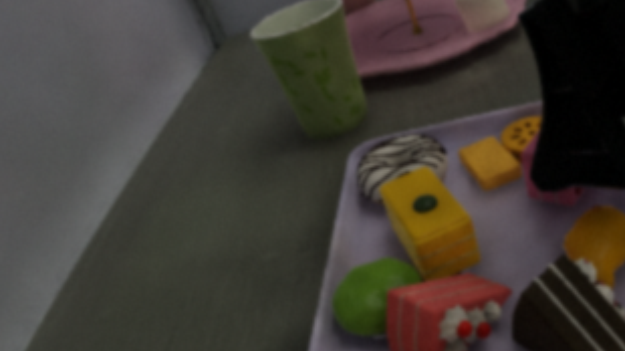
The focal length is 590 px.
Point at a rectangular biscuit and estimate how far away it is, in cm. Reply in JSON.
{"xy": [486, 156], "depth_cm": 40.0}
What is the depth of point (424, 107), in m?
0.523
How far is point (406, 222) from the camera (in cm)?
33.3
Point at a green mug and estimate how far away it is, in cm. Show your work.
Pixel: (313, 81)
Endpoints: (282, 86), (352, 51)
Apparent size = √((352 − 282)² + (86 − 51)²) = 78 px
Physical size ≈ 7.0 cm
Distance = focal length × physical size ÷ apparent size = 590 × 7.0 ÷ 78 = 52.9 cm
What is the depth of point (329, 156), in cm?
51.1
